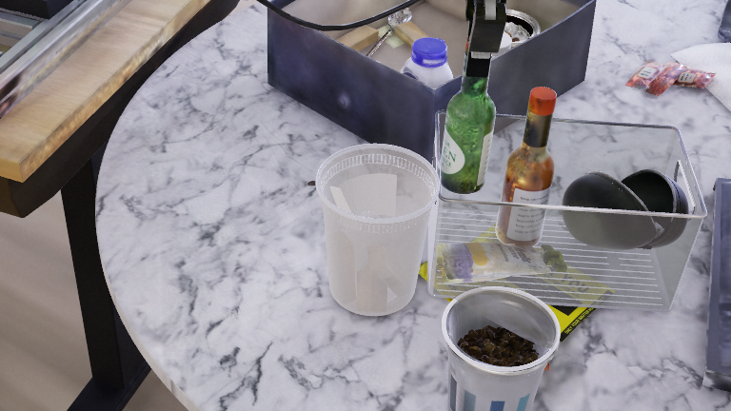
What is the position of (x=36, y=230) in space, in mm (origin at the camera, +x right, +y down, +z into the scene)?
(-680, 52, 2289)

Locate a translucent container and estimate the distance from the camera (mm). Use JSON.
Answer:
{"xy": [379, 172], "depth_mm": 1094}

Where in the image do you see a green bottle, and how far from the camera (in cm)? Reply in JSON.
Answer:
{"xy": [460, 179], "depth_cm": 112.6}

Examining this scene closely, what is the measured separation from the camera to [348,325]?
1.079 metres

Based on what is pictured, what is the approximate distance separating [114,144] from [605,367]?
61.6 cm

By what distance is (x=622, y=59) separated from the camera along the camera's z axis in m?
1.482

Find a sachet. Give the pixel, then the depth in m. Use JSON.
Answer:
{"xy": [669, 74], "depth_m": 1.437}

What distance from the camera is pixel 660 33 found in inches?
60.59

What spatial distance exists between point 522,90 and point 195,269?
45.9 centimetres

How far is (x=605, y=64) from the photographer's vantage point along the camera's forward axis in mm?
1471

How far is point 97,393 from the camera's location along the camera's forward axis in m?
1.817

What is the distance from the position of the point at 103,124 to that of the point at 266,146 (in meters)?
0.217

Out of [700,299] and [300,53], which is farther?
[300,53]

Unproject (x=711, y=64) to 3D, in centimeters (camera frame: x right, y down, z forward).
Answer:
(46.0, -18.8, 147.0)

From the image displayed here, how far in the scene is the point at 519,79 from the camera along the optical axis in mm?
1309

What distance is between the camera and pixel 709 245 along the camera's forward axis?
1194mm

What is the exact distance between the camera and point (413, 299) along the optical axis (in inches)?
43.75

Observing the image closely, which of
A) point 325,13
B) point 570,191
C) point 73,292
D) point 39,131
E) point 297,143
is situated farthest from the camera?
point 73,292

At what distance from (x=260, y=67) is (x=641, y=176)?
20.83 inches

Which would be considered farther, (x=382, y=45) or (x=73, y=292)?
(x=73, y=292)

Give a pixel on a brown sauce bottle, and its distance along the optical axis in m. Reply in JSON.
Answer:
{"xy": [523, 184], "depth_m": 1.111}

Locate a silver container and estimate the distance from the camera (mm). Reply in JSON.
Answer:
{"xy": [503, 387], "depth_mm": 895}
